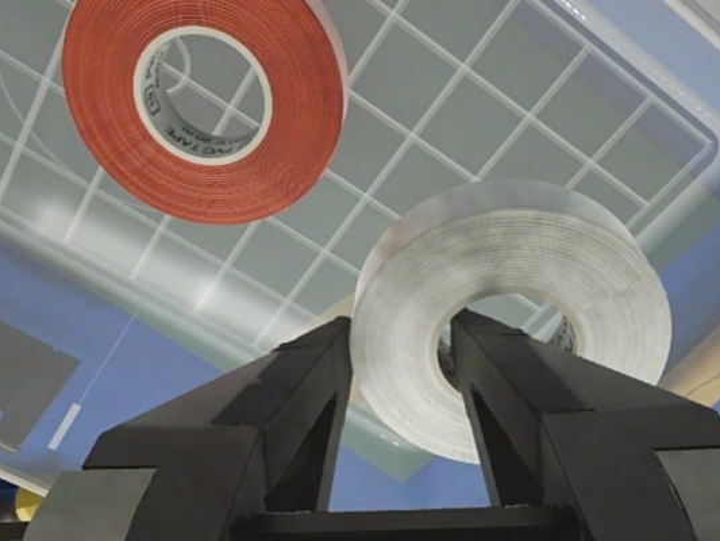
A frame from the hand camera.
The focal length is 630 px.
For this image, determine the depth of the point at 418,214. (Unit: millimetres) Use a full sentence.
The z-distance from the camera to the point at 418,214 is 143 millimeters.
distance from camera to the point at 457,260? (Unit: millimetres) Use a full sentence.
From where the picture was taken, the point at 457,260 is about 136 millimeters away.
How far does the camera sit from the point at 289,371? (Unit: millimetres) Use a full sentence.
The picture puts the point at 289,371 at a depth of 117 millimeters.
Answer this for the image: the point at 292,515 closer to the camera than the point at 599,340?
Yes.
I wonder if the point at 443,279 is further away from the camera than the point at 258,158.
No.
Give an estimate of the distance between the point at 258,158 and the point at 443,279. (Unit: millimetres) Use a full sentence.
The distance separating the point at 258,158 and the point at 443,279 is roughly 64 millimeters.
